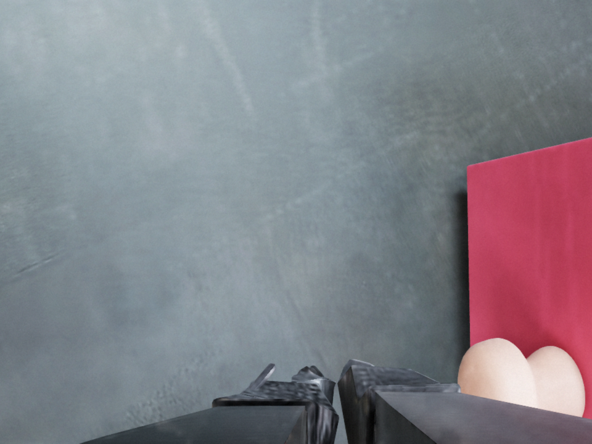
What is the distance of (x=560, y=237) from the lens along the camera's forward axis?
14.1cm

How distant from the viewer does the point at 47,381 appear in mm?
171

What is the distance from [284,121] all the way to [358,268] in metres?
0.050

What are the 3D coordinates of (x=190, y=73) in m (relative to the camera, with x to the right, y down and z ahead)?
(-0.030, -0.042, 0.181)

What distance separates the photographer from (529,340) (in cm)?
15.4

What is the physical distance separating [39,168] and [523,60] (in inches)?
6.01

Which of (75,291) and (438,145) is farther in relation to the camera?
(438,145)

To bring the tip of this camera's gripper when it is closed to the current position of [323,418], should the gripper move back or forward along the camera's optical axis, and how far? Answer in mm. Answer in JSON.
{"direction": "back", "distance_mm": 29}

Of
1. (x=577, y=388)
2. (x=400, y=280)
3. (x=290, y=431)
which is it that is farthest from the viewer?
(x=400, y=280)

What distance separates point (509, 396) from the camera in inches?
5.02

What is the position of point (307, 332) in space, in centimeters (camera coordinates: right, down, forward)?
(0.3, 3.3, 18.7)

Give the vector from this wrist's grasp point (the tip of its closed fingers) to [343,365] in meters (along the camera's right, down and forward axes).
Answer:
(0.007, 0.013, 0.073)

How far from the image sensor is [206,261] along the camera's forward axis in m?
0.181

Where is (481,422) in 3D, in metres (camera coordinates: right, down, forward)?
(0.018, 0.019, 0.059)

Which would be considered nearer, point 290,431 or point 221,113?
point 290,431

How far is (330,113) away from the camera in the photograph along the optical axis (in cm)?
19.0

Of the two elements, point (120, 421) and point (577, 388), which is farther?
point (120, 421)

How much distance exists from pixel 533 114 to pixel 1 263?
0.167 meters

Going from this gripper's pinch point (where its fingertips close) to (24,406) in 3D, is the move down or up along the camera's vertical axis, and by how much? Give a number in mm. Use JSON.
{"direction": "down", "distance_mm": 18}

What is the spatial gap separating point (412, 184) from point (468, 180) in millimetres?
19

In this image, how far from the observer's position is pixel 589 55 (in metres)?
0.211

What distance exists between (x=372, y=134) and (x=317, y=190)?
2.5cm

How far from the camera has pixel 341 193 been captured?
190 millimetres

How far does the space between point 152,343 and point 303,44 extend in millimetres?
98

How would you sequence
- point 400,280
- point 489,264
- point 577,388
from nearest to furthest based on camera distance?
point 577,388 < point 489,264 < point 400,280

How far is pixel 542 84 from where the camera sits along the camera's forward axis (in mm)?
206

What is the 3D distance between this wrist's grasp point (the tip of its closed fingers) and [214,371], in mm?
73
